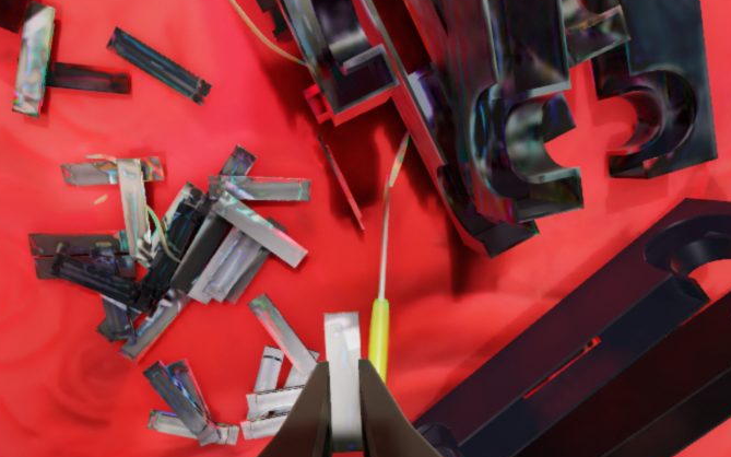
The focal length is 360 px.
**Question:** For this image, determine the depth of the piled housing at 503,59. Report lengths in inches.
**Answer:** approx. 5.0in

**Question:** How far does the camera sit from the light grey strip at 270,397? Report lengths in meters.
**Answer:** approx. 0.170m

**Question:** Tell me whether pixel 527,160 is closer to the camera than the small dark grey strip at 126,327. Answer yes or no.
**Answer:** yes

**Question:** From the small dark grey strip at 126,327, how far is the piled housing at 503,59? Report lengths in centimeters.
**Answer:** approx. 19.0cm

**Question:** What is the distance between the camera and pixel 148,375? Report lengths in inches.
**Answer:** approx. 6.5in

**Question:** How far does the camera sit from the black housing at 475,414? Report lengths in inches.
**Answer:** approx. 6.3in

